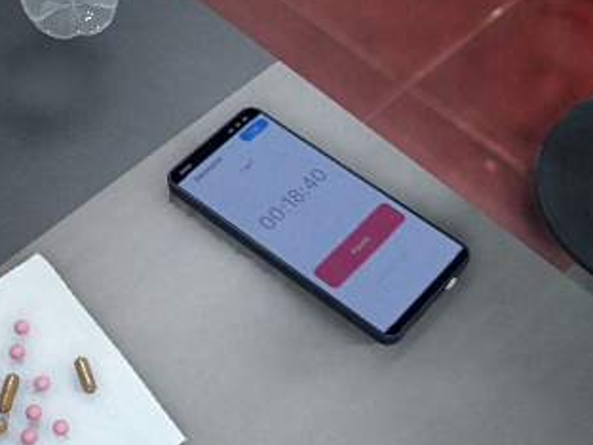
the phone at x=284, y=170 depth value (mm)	575
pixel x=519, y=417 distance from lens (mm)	504
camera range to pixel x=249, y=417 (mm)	503
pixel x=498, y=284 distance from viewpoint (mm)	546
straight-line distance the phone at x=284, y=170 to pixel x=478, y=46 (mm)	1181
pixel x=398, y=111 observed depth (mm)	1604
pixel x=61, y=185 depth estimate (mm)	581
